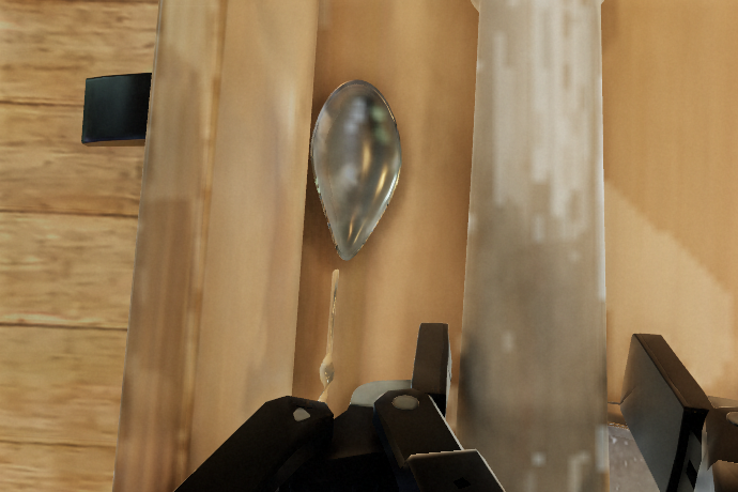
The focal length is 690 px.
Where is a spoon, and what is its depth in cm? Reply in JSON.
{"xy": [347, 124], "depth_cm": 20.0}
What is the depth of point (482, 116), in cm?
17.7
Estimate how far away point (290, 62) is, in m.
0.181
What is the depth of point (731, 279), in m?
0.207
